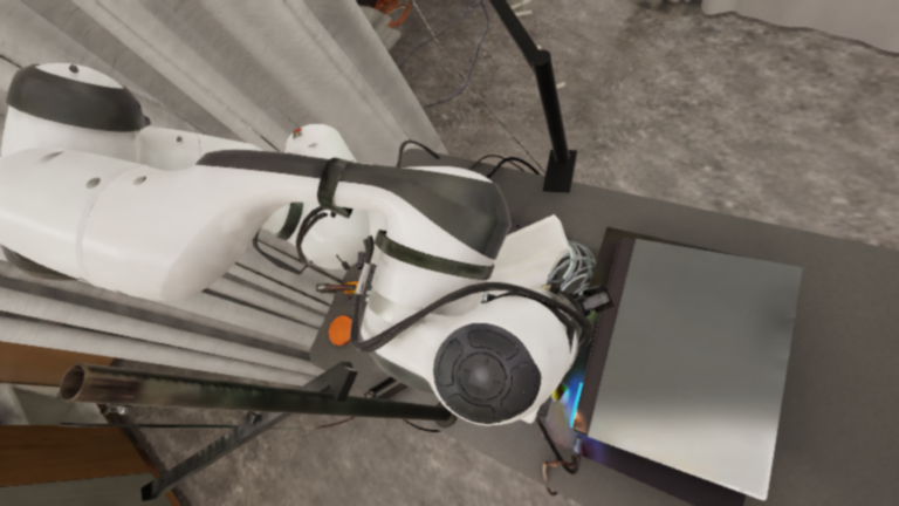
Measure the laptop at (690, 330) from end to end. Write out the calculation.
Real size ≈ 33.8 cm
Edge pixels: (667, 466), (704, 250)
Size in pixels = √((704 − 667)² + (466 − 250)²) = 219 px
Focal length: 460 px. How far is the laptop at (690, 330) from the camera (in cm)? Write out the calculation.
Depth = focal length × real size / size in pixels = 460 × 33.8 / 219 = 71.0 cm
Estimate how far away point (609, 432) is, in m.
0.716
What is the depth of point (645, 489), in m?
0.789
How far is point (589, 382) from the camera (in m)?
0.751
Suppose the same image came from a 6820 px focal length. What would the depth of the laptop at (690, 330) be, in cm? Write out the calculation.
Depth = focal length × real size / size in pixels = 6820 × 33.8 / 219 = 1052.6 cm
